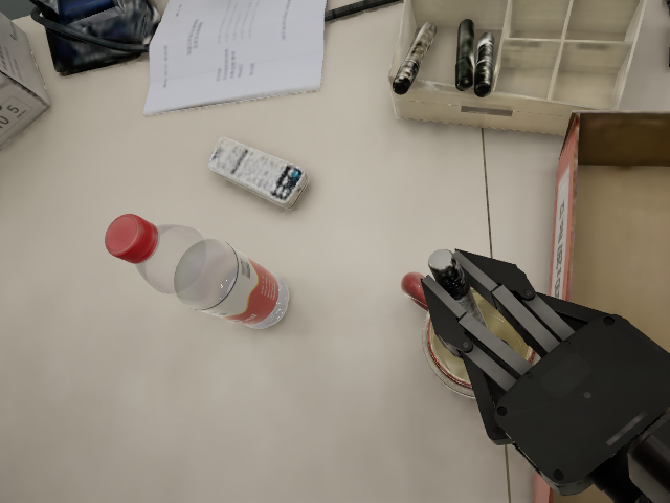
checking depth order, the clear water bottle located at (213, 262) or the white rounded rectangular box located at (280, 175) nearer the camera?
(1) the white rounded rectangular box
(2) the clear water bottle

(2) the clear water bottle

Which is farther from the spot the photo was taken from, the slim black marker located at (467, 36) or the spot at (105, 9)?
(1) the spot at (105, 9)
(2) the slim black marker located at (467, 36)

(1) the spot at (105, 9)

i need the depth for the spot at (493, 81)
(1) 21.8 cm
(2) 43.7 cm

(2) 43.7 cm

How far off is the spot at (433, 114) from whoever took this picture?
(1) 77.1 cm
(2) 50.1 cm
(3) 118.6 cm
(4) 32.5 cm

(2) 50.1 cm

